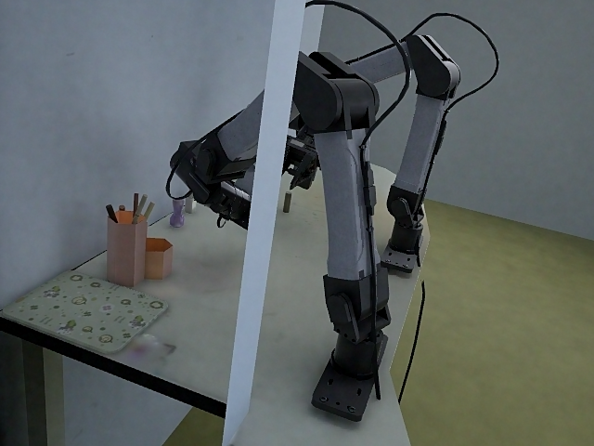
What is the depth separation between the point at (150,321) and the point at (400,269), the farther of the two?
Answer: The point at (400,269) sits 10.6 inches further back.
What is the distance between the camera and the green patterned slab @ (68,305)?
Answer: Roughly 32.3 inches from the viewpoint.
Say the depth of the point at (398,380).
Answer: Somewhere near 76.8 inches.
Which is closest to the camera between the point at (506,439) and the point at (430,85)?
Answer: Pretty sure it's the point at (430,85).
